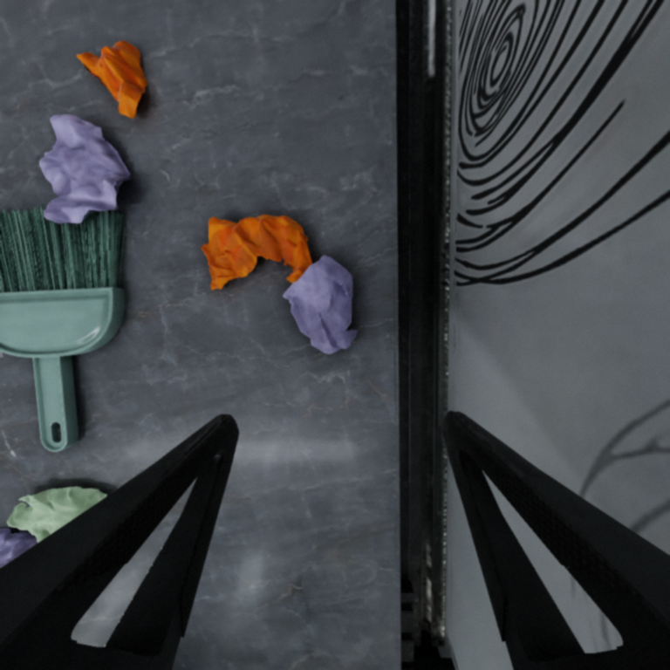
> the purple paper scrap seen at (324, 325), width
Give it in cm. Roughly is fine. Tell me briefly.
About 5 centimeters across.
